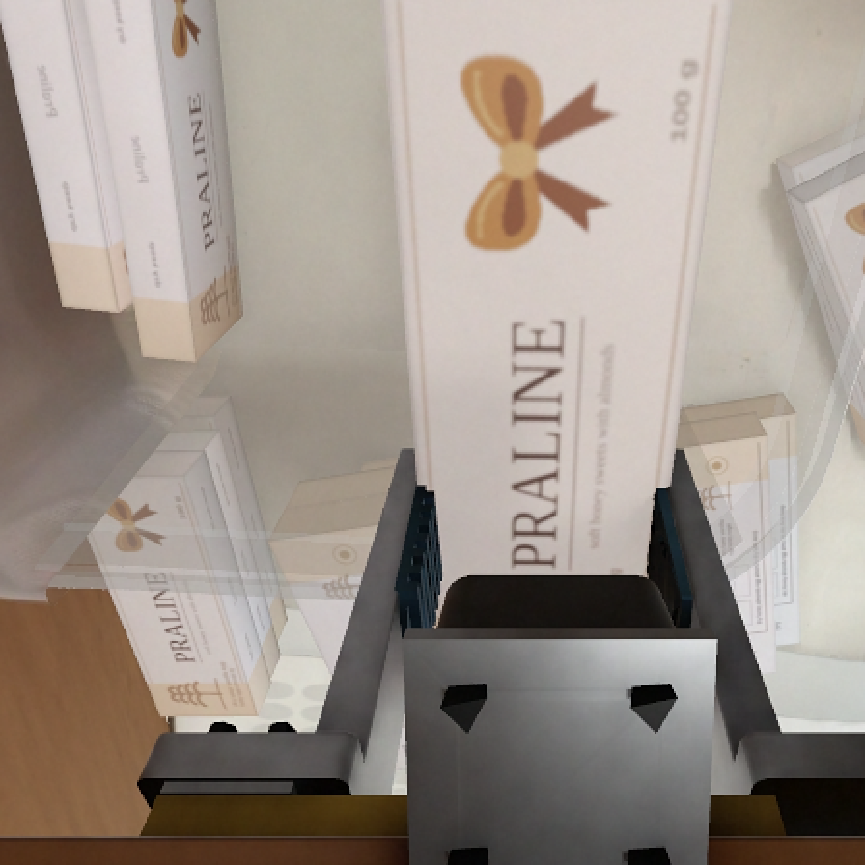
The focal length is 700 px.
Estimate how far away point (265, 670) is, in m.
0.38
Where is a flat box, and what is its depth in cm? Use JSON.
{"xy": [597, 294], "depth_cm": 12.5}
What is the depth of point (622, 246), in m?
0.12
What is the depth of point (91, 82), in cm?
24.1
